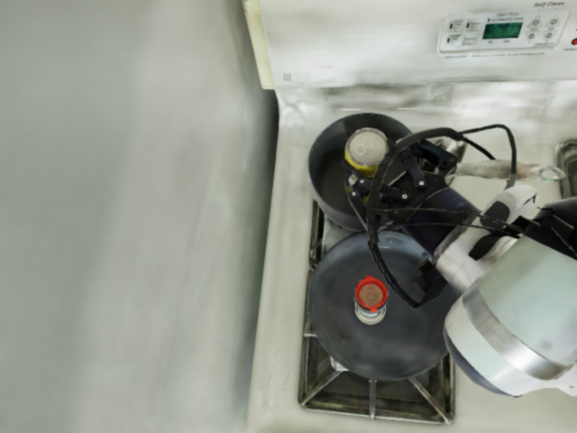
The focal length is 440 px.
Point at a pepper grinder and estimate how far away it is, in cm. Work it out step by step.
Location: (375, 299)
Edges: (354, 299), (387, 299)
Span in pixels = 387 - 354 = 33 px
Physical span ~ 3.9 cm
Distance from the camera = focal length * physical span / span in pixels = 440 * 3.9 / 33 = 52.0 cm
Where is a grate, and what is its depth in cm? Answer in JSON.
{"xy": [367, 414], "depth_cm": 62.4}
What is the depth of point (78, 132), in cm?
30.3
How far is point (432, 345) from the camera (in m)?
0.59
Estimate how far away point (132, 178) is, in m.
0.37
